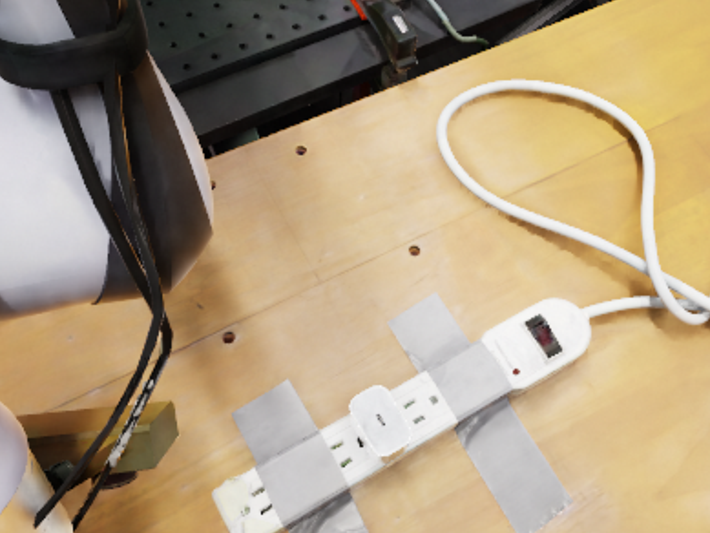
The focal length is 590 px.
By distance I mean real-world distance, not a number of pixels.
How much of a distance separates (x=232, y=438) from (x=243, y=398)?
0.096 ft

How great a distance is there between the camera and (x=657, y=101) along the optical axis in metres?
0.547

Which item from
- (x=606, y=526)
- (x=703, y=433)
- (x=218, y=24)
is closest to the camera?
(x=606, y=526)

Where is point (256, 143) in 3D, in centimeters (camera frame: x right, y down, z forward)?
(-7.9, -10.0, 52.7)

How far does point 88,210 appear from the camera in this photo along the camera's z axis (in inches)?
8.62

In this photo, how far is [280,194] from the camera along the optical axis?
1.658ft

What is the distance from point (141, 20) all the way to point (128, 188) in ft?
0.164

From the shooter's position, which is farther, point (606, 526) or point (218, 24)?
point (218, 24)

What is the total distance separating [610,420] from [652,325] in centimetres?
9.0

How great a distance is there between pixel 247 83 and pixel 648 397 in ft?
1.397

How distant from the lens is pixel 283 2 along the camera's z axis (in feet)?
1.878

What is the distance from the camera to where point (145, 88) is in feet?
0.679

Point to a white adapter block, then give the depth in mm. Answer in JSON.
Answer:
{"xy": [380, 411], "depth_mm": 356}

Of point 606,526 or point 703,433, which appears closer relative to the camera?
point 606,526

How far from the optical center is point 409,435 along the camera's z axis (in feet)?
1.145

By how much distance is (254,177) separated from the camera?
51.2 centimetres

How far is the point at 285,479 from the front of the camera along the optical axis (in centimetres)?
37.9

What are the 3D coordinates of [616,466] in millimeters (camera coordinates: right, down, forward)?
(193, 148, 402)
